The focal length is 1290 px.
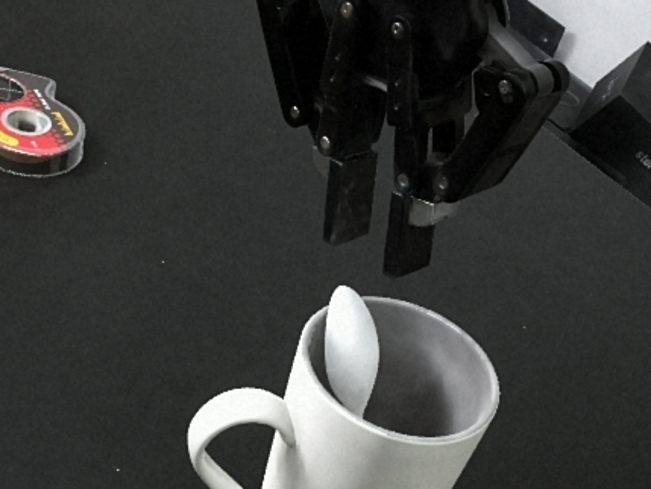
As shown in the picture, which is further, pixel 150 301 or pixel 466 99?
pixel 150 301

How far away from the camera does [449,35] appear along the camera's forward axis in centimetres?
44.4

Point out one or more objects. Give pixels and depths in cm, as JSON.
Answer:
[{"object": "white spoon", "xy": [355, 360], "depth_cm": 54.0}, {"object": "clear tape dispenser", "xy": [25, 123], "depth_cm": 79.3}]

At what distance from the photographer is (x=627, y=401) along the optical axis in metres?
0.752

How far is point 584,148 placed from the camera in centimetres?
124.1

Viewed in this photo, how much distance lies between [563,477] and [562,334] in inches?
4.75

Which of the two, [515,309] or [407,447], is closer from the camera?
[407,447]

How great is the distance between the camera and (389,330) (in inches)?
22.27

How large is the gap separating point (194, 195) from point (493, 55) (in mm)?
382

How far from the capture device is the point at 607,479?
696mm

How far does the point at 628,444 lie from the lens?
2.373 feet

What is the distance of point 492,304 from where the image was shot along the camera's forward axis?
0.790 m

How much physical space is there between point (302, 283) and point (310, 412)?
0.820 feet

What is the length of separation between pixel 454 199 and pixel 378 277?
1.058ft

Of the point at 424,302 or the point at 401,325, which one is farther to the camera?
the point at 424,302

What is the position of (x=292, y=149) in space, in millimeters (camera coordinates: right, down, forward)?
(-22, -64, 864)

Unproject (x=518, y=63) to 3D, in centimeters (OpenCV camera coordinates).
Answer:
(6.5, -6.1, 43.4)

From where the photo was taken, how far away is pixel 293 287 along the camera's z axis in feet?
2.464
